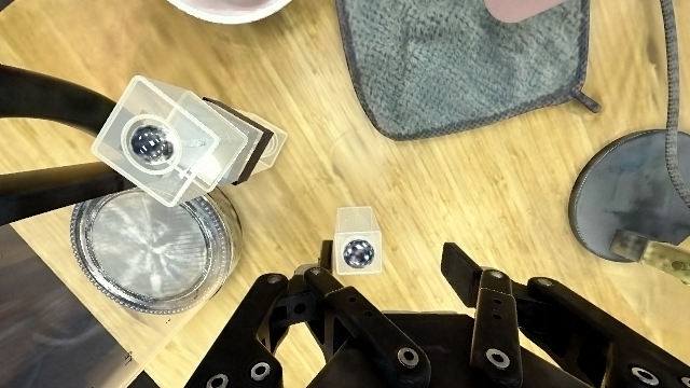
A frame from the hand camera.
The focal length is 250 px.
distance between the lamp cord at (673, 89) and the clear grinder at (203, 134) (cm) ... 39
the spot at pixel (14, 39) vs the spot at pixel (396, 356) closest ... spot at pixel (396, 356)
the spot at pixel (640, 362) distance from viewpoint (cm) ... 7
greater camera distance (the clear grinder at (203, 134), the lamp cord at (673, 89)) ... lamp cord
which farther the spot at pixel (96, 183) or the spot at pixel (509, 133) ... spot at pixel (509, 133)
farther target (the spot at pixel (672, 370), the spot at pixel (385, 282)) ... spot at pixel (385, 282)
